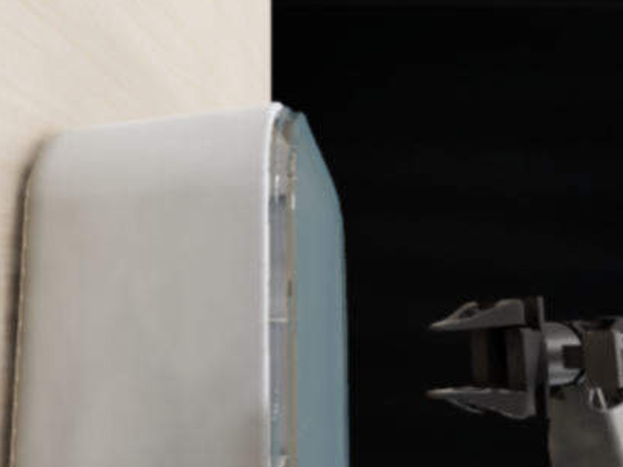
Operator: What is the distance between the camera and pixel (259,356)? I need it in metres. Tell me briefly.
Robot: Approximately 0.168 m.
Operator: Guess how far pixel (506,393) is from the lens. I need it in metres. Tell me briefly.
Robot: Approximately 0.463 m.
Operator: How far does the camera sit from pixel (206,370)? I need it in metres. Tell me briefly.
Robot: Roughly 0.170 m.
Operator: How far from pixel (186,376) is pixel (594,216)? I need it in metres. Tell me briefly.
Robot: roughly 1.309 m
Operator: What's farther from the viewpoint: pixel (415,402) or pixel (186,376)? Answer in a sentence.
Robot: Pixel (415,402) is more distant.
